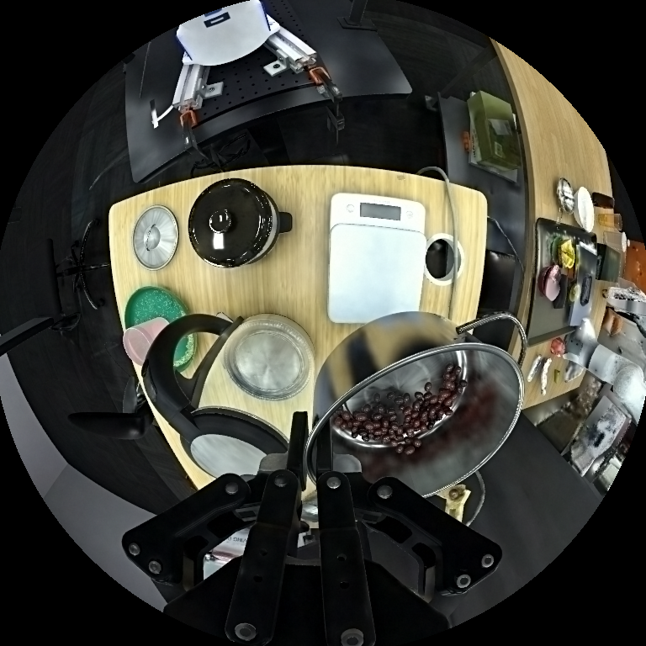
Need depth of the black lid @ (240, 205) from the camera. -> The depth is 24 centimeters.
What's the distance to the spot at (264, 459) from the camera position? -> Around 8 centimeters.
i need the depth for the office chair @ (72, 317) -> I'd say 85 centimeters.
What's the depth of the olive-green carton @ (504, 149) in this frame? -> It's roughly 62 centimeters from the lens.
